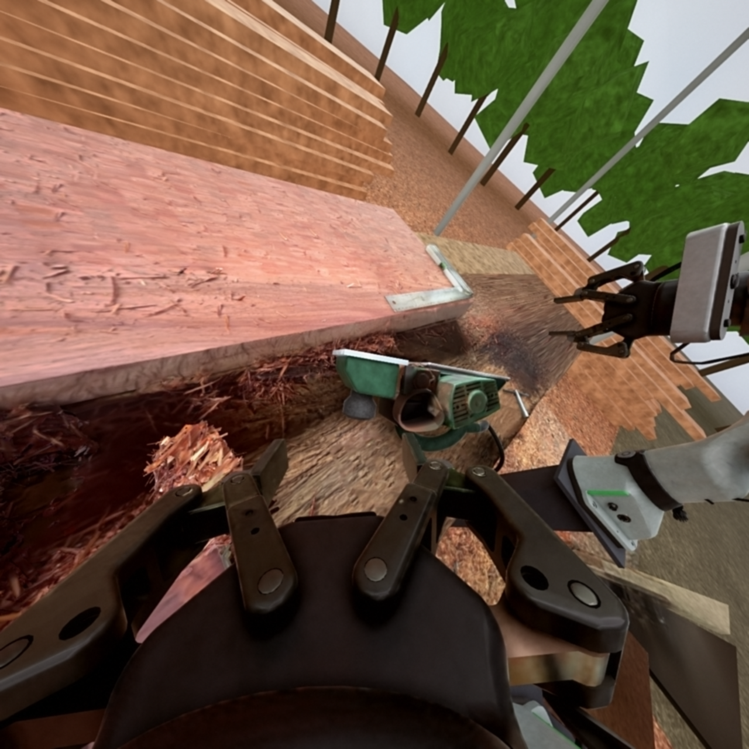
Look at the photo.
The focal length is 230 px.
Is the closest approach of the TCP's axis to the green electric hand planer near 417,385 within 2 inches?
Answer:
No.
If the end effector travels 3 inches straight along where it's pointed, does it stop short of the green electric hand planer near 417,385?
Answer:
Yes.
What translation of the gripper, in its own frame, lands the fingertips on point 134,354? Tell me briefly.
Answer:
Looks like 8.8 inches to the left, 2.1 inches up and 4.1 inches forward.
